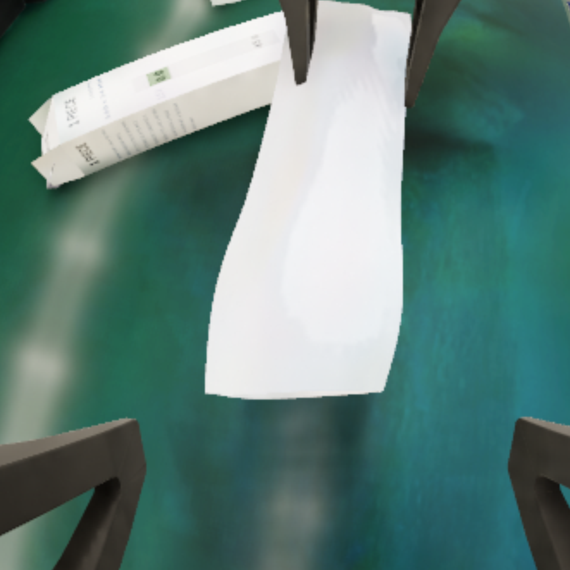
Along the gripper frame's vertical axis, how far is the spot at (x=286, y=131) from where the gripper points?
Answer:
2.7 in up
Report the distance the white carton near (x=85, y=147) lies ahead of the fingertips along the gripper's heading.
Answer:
6.9 in
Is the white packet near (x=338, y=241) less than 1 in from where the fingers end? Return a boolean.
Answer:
false
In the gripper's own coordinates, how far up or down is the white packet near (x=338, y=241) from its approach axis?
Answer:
1.4 in up
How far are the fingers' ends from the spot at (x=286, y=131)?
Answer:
4.5 in
